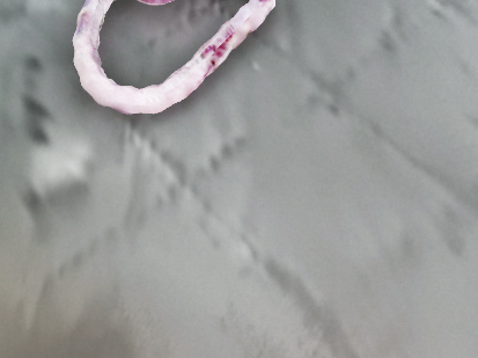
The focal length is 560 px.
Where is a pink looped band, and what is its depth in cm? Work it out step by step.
Position in the image: (151, 100)
Endpoints: (72, 40), (243, 40)
Size in the image = 243 − 72 = 171 px
True size ≈ 5.3 cm
Distance = focal length × true size ÷ size in the image = 560 × 5.3 ÷ 171 = 17.4 cm
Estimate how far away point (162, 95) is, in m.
0.167
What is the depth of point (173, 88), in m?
0.167
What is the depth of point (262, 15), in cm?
17.7
